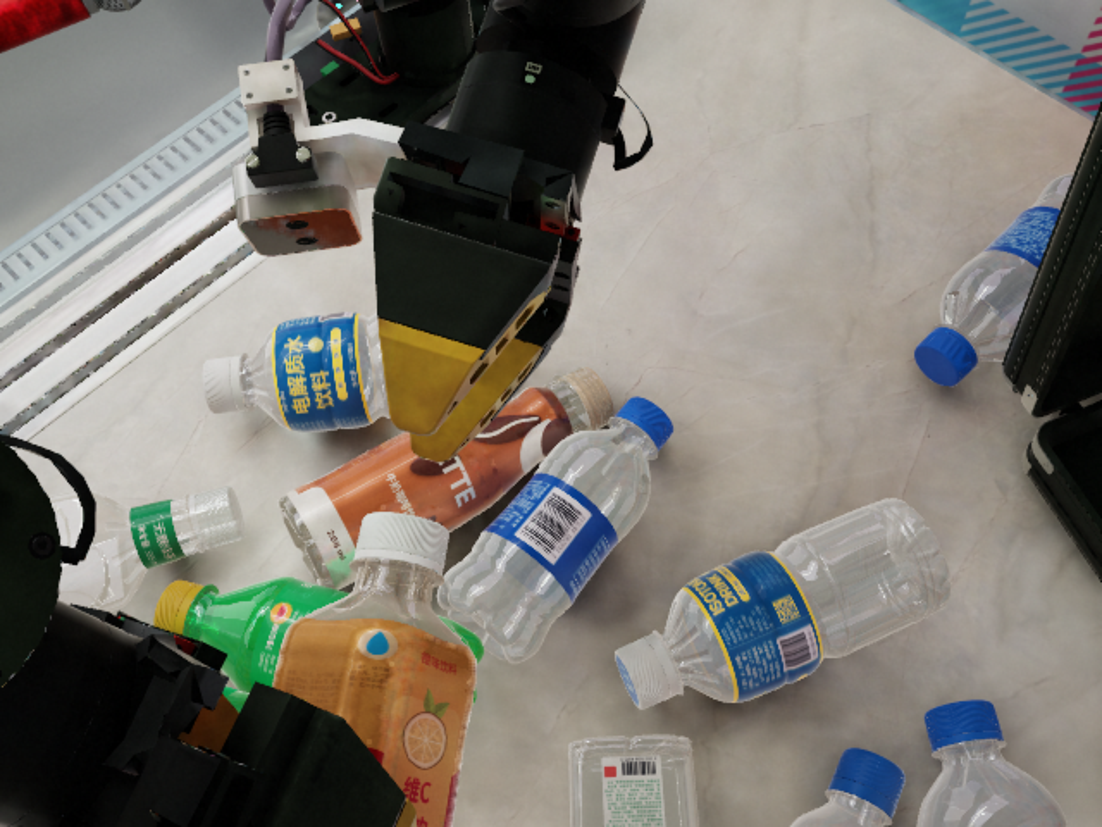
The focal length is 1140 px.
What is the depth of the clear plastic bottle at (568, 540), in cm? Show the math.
Physical size ≈ 5.5 cm
Edge pixels: (516, 495), (598, 566)
Size in the image = √((598 - 516)² + (566 - 495)²) = 108 px
Depth = focal length × physical size / size in the image = 1140 × 5.5 / 108 = 58.1 cm
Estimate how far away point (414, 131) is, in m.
0.380
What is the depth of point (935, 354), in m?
0.618
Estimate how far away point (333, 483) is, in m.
0.573
